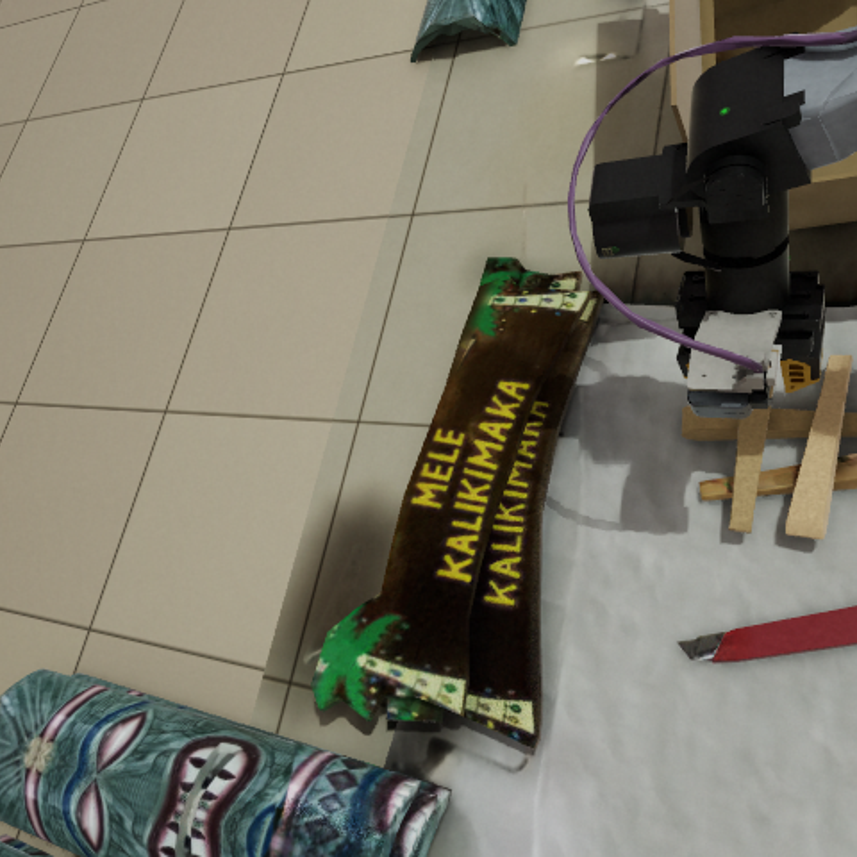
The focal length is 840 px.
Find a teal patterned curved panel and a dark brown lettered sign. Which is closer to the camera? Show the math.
Teal patterned curved panel: at (400, 843), depth ≈ 71.5 cm
Dark brown lettered sign: at (491, 391), depth ≈ 89.5 cm
Compare the depths: 71.5 < 89.5
Closer: teal patterned curved panel
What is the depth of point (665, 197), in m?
0.568
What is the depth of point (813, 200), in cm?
73.2
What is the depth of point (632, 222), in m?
0.598
